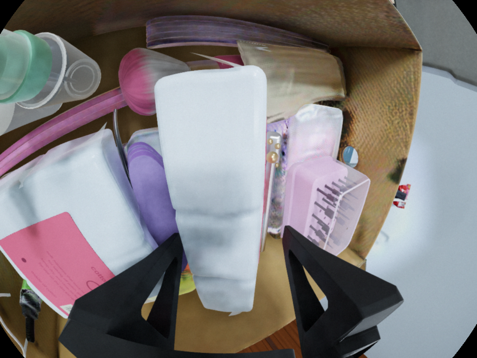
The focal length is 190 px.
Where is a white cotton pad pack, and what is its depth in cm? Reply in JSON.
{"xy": [226, 249], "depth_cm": 8.1}
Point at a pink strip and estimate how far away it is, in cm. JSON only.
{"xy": [84, 109], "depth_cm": 8.0}
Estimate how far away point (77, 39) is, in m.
0.070
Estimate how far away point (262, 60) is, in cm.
10.9
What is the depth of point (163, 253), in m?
0.082
